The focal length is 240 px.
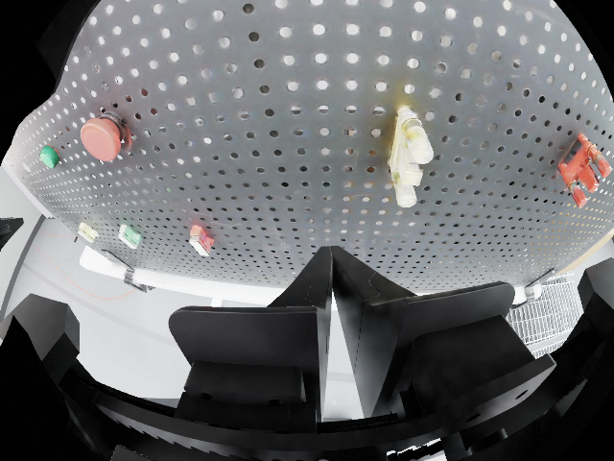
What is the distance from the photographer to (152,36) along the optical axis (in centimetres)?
8.1

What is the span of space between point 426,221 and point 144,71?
25.0 centimetres

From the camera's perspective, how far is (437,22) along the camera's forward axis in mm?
72

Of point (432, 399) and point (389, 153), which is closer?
point (432, 399)

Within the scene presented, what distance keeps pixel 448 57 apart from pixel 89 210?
1.361 ft

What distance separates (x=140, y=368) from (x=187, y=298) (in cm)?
56.1

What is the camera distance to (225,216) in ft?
0.741

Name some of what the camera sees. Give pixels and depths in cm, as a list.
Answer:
- green push button (49, 159): 13.9 cm
- red button (100, 131): 11.1 cm

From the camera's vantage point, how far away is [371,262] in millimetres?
283

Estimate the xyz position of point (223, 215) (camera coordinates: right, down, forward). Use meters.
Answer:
(-0.082, -0.015, 0.225)

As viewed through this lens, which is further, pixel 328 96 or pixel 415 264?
pixel 415 264

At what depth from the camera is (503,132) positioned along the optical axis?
0.113 m

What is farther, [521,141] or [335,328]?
[335,328]

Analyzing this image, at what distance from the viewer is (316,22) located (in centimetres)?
8.3

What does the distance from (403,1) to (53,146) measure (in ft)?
1.041

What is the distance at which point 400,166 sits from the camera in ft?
0.400

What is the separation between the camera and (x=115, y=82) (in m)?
0.101

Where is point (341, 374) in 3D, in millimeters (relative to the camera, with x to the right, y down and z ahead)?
(163, 688, 1005)
